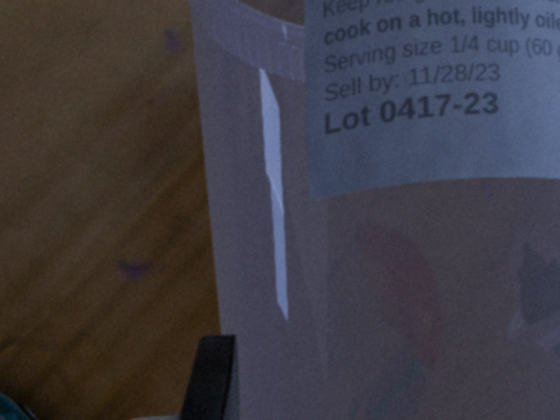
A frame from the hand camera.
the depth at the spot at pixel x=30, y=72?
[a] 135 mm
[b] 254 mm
[b]
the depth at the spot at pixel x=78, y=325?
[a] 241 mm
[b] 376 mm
[a]
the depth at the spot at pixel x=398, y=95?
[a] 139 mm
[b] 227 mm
[a]
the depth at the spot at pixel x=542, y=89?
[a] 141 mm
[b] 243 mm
[a]
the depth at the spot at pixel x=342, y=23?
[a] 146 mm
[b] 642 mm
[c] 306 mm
[a]
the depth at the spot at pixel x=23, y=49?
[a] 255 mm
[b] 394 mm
[a]
